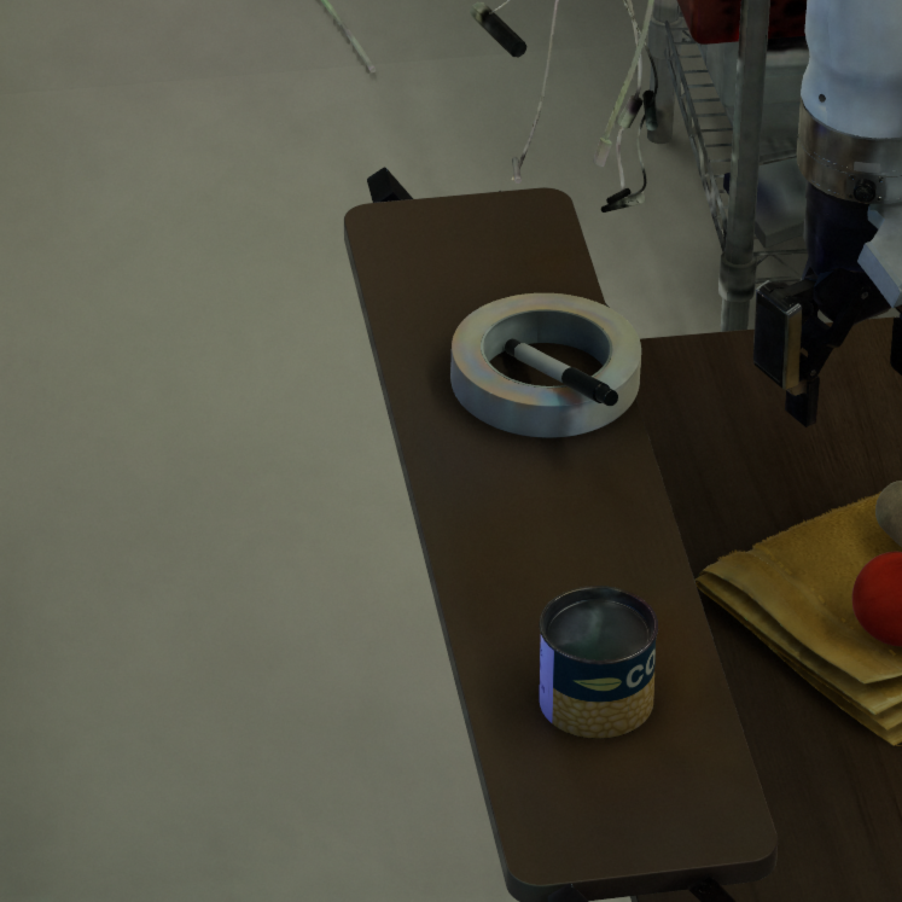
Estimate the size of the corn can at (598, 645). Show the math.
Real size ≈ 8.5 cm
Edge pixels: (598, 585), (598, 738)
Apparent size = 738 - 585 = 153 px
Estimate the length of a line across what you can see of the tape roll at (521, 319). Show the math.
Real size ≈ 11.3 cm
Edge pixels: (451, 365), (641, 365)
Apparent size = 641 - 451 = 190 px
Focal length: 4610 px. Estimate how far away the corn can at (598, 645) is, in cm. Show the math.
Distance from the camera = focal length · real size / apparent size = 4610 · 8.5 / 153 = 256.1 cm
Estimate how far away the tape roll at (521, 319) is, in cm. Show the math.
Distance from the camera = focal length · real size / apparent size = 4610 · 11.3 / 190 = 274.2 cm
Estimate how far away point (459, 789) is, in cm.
372.1
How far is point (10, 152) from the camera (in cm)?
444.1
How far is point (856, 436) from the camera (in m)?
2.95
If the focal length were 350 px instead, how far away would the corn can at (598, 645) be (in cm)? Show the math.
Distance from the camera = focal length · real size / apparent size = 350 · 8.5 / 153 = 19.4 cm
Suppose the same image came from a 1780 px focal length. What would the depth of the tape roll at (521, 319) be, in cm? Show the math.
Distance from the camera = focal length · real size / apparent size = 1780 · 11.3 / 190 = 105.9 cm
